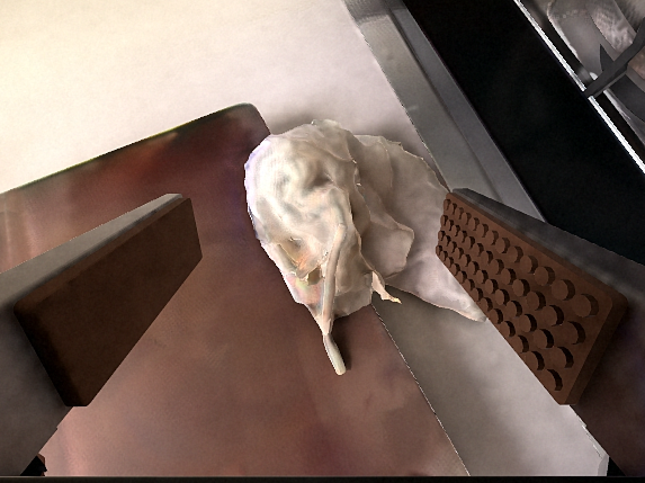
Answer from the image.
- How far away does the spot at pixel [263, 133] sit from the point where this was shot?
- approx. 16.5 cm
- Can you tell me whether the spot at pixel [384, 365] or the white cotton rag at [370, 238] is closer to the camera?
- the spot at pixel [384, 365]
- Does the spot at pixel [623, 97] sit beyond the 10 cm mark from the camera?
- yes
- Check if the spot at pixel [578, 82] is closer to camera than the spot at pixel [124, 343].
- no
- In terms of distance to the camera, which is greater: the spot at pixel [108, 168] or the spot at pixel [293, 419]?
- the spot at pixel [108, 168]
